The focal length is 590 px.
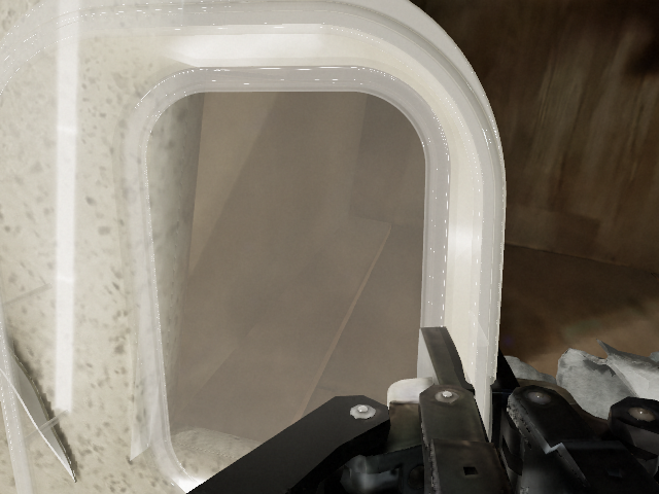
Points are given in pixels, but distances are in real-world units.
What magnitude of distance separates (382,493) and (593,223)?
104.3 cm

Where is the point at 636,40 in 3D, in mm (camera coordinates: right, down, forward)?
(505, -339, 967)

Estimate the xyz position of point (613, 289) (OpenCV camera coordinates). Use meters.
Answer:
(0.398, 0.060, 0.826)

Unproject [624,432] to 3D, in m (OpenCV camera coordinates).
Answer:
(0.057, 0.036, 0.114)

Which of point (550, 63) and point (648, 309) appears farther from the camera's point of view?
point (550, 63)

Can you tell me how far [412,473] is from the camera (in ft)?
0.402

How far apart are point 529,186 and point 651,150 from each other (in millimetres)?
204

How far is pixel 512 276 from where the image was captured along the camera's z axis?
2.689 feet

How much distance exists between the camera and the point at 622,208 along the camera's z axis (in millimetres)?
1033

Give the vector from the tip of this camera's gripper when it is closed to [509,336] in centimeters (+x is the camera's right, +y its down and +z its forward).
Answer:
(15.2, 6.0, 44.4)

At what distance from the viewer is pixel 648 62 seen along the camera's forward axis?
3.185 feet

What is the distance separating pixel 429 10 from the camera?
102.1 centimetres

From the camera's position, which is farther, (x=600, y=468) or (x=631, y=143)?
(x=631, y=143)

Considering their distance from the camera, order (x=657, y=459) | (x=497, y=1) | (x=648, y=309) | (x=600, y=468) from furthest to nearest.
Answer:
(x=497, y=1) > (x=648, y=309) > (x=657, y=459) > (x=600, y=468)

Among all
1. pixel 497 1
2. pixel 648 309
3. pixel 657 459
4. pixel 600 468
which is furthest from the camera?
pixel 497 1

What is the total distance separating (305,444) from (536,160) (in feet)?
3.365

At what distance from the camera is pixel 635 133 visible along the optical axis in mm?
1000

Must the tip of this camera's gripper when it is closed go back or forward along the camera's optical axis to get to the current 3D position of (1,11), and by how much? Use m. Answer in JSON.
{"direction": "forward", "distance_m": 0.093}

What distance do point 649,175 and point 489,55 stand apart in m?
0.344

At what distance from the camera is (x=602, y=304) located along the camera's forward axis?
2.484 ft

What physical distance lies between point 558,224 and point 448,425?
103.1 cm

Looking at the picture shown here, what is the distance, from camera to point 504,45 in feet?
3.314

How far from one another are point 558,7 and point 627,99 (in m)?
0.193

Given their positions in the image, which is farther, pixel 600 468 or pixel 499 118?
pixel 499 118

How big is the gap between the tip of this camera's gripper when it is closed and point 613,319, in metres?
0.621

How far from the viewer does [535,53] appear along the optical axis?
3.289ft

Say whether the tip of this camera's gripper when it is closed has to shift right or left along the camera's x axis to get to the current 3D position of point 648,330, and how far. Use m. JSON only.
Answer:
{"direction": "right", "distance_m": 0.337}
